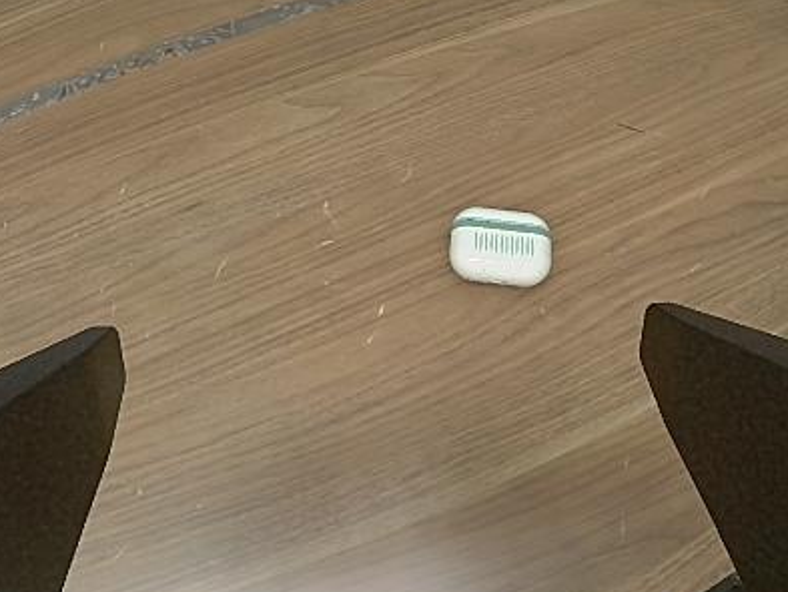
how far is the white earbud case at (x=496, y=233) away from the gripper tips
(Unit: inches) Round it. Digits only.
12
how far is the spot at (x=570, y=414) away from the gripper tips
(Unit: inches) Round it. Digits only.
12
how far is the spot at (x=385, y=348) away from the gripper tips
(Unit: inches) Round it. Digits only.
11
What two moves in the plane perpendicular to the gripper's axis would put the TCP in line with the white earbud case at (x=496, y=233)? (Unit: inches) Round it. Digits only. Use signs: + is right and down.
3, 3
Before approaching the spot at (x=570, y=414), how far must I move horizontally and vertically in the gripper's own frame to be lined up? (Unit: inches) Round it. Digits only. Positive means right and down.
5, 6
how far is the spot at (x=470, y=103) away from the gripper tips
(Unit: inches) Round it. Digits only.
15
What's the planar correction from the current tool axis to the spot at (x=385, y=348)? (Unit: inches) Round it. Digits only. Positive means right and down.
1, 5
